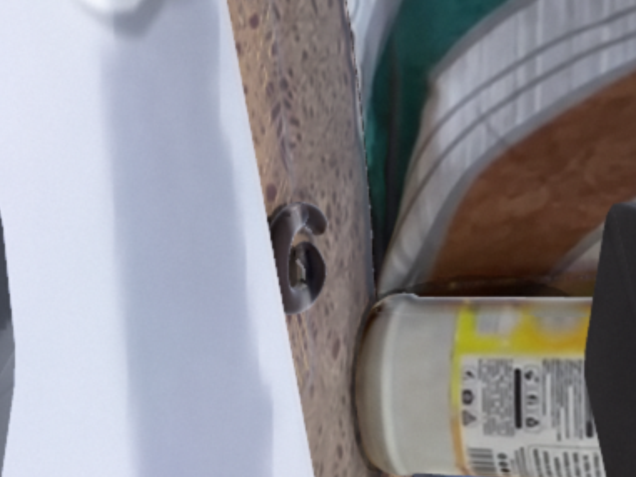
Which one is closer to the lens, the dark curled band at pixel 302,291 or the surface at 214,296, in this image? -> surface at 214,296
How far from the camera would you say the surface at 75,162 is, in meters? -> 0.259
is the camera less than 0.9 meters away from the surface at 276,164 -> yes
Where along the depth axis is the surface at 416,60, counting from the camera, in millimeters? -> 591
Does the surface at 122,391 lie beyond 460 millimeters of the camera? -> no
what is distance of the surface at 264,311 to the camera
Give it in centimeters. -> 34.5
